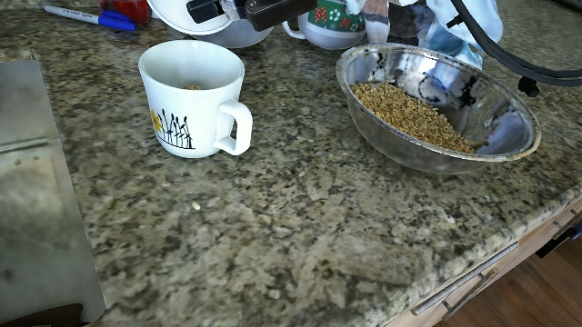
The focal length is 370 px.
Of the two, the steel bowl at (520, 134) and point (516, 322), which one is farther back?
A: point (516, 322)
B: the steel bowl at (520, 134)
A: point (516, 322)
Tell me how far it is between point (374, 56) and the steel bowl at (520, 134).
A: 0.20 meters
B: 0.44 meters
A: 0.20 meters
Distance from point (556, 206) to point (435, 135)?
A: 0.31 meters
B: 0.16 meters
B: 0.16 meters
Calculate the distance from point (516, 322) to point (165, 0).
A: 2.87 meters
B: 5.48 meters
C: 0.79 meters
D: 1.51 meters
D: 1.51 meters
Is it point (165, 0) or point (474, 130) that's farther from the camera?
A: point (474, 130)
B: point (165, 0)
A: point (474, 130)
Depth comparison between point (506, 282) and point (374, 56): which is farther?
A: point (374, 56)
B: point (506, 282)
B: point (506, 282)
